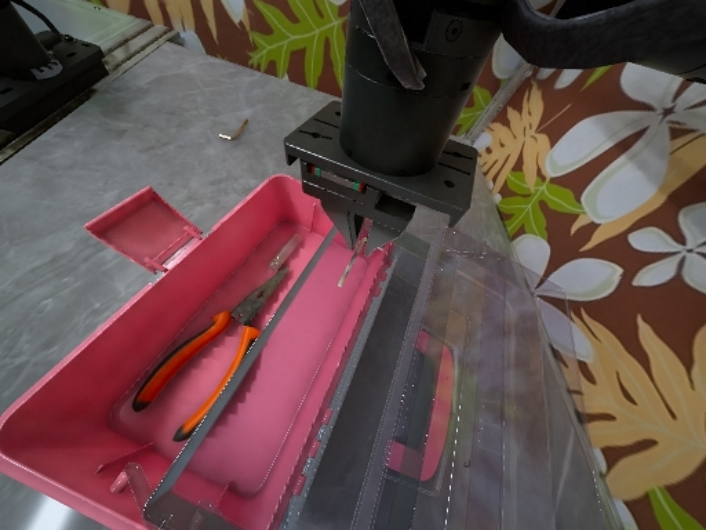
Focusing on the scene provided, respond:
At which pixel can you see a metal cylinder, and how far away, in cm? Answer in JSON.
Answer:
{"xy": [290, 247], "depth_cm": 26.4}

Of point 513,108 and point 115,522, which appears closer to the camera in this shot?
point 115,522

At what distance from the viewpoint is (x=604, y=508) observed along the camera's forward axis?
0.23 meters

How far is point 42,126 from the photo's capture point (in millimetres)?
272

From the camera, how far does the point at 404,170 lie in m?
0.10

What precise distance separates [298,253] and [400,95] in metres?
0.22

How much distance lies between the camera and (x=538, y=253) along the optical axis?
383 millimetres

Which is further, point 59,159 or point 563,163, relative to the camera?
point 563,163

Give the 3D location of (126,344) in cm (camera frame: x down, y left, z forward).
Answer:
(5.7, 16.4, 15.5)

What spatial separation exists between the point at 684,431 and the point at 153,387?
19.58 inches

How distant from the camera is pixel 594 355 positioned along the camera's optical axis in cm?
28.9

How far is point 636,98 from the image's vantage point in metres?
0.29

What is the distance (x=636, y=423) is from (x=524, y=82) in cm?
62.5

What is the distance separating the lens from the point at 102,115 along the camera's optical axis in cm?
30.4

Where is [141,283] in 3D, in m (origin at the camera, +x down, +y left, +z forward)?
(0.019, 0.215, 0.218)

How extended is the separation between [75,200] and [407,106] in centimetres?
36.7

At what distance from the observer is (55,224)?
0.22m

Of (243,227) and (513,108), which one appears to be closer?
(243,227)
